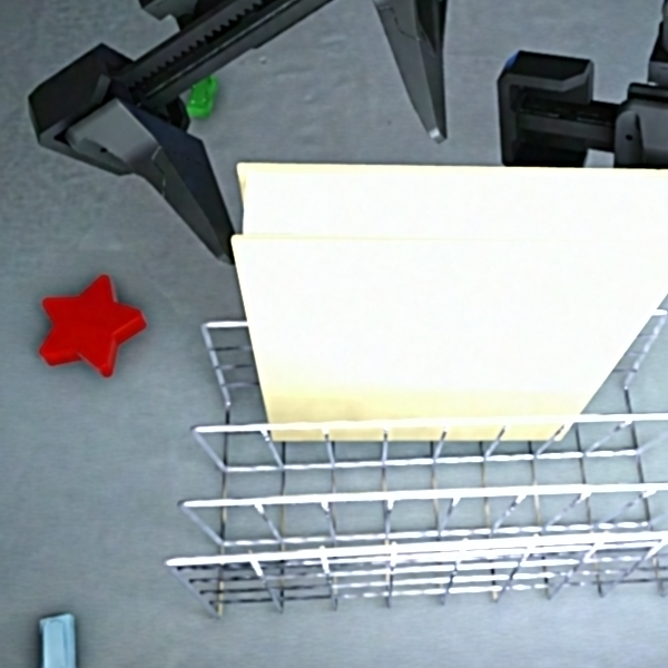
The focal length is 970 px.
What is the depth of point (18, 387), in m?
0.577
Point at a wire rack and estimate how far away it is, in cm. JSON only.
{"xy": [310, 562], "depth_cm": 40.8}
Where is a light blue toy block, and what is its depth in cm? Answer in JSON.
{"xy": [55, 649], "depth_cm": 49.4}
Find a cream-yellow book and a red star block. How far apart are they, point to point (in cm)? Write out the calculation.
Cream-yellow book: pixel (575, 264), depth ~ 34.8 cm
Red star block: pixel (97, 310), depth ~ 58.5 cm
Gap in the image plane ~ 25.0 cm
Depth gap = 58.5 - 34.8 = 23.7 cm
Straight-line distance = sqrt(gap in the image plane**2 + depth gap**2) = sqrt(25.0**2 + 23.7**2) = 34.4 cm
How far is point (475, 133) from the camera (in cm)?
67.9
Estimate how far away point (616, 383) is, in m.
0.587
